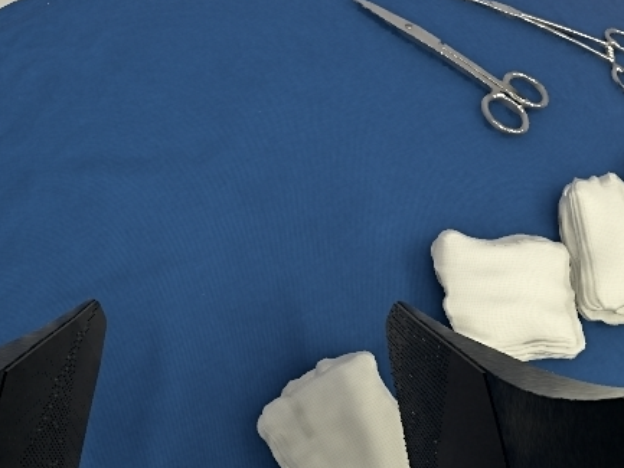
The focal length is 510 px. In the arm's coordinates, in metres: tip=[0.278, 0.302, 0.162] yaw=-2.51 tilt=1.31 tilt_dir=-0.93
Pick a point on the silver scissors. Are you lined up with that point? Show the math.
Silver scissors: pixel (434, 46)
Where the gripper would land if lowered vertically: (250, 355)
Error right in the picture ≈ 0.108 m
Error up in the picture ≈ 0.174 m
Picture right, in the arm's axes = (cos(yaw), sin(yaw)) = (cos(-2.51), sin(-2.51)) = (-0.807, -0.590)
Picture up, in the arm's axes = (-sin(yaw), cos(yaw)) = (0.590, -0.807)
Move = error right × picture right + error up × picture up = 0.108 × (-0.807, -0.590) + 0.174 × (0.590, -0.807) = (0.016, -0.204) m
Goal = tip + move = (0.278, 0.302) + (0.016, -0.204) = (0.294, 0.098) m
Length of the move = √(0.016² + (-0.204)²) = 0.205 m
Lined up (within 0.02 m)? 0.205 ≥ 0.02, so no
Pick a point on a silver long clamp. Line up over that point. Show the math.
Silver long clamp: pixel (610, 54)
Where the gripper would land if lowered vertically: (250, 355)
Error right in the picture ≈ 0.249 m
Error up in the picture ≈ 0.192 m
Picture right, in the arm's axes = (cos(yaw), sin(yaw)) = (cos(-2.51), sin(-2.51)) = (-0.807, -0.590)
Picture up, in the arm's axes = (-sin(yaw), cos(yaw)) = (0.590, -0.807)
Move = error right × picture right + error up × picture up = 0.249 × (-0.807, -0.590) + 0.192 × (0.590, -0.807) = (-0.088, -0.302) m
Goal = tip + move = (0.278, 0.302) + (-0.088, -0.302) = (0.190, 0.000) m
Length of the move = √((-0.088)² + (-0.302)²) = 0.315 m
Lined up to begin with (within 0.02 m)? 0.315 ≥ 0.02, so no
